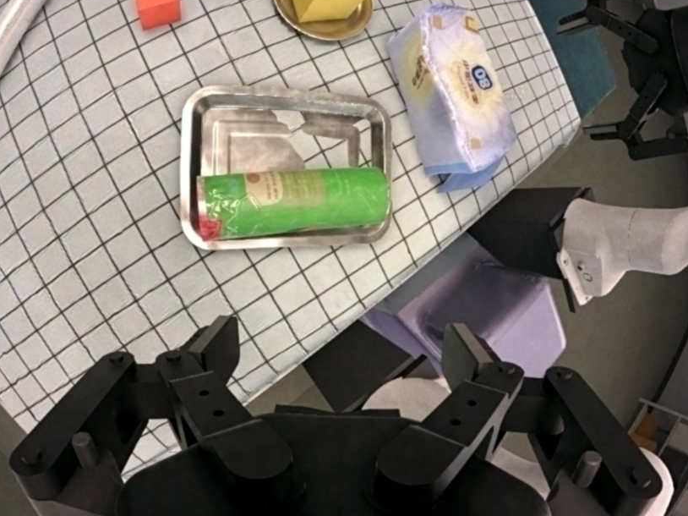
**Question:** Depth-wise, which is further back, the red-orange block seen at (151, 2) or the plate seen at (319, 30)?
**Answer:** the plate

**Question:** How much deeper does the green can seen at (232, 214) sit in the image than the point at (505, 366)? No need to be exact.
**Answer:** 0.23 metres

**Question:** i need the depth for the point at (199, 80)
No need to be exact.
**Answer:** 0.36 metres

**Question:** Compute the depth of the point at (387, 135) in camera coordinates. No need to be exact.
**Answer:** 0.44 metres

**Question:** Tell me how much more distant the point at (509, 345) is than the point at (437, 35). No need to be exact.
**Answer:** 0.20 metres

